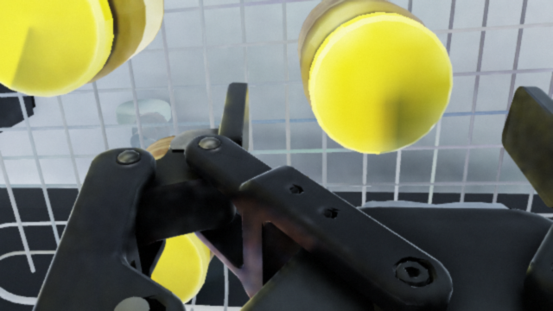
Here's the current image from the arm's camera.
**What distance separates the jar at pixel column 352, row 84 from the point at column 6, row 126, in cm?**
roughly 64.2 cm

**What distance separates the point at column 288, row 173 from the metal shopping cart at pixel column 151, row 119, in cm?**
roughly 58.0 cm

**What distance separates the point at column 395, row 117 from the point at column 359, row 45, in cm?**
roughly 3.7 cm

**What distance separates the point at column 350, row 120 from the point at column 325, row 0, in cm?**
roughly 10.5 cm

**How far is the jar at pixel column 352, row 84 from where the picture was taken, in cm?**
roughly 21.3 cm

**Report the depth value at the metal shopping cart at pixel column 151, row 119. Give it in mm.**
roughly 648 mm

